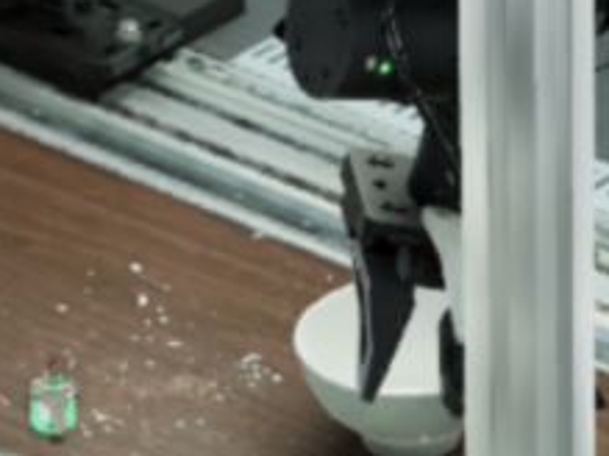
<question>Which of these two is further from the camera: the surface at column 443, row 154, the key @ column 57, row 393?</question>
<answer>The key @ column 57, row 393.</answer>
<question>Quick check: how far is the surface at column 126, row 204 from the key @ column 57, row 393? I need it in feet.</question>
<answer>0.6 feet.</answer>
<question>Guess how far the surface at column 209, row 404 is from the lens. I need it in feet.</question>
<answer>9.2 feet.</answer>
